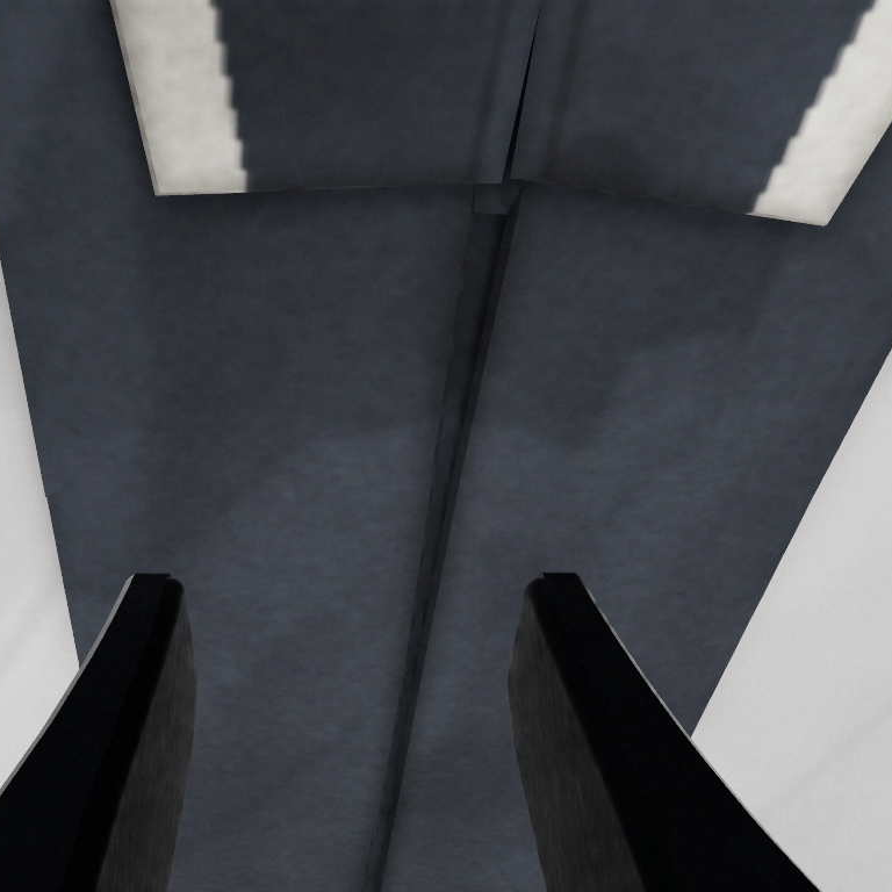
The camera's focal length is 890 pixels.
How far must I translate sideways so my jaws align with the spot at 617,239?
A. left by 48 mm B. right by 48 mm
B
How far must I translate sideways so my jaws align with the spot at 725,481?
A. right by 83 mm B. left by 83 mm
A
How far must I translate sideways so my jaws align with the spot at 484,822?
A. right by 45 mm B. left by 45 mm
A
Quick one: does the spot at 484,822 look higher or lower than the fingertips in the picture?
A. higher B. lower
B
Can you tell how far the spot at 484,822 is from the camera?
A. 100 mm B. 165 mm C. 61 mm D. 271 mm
D
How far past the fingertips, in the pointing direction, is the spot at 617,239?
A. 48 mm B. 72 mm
B
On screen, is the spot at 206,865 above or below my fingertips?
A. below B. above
A
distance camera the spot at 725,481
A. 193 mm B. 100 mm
A
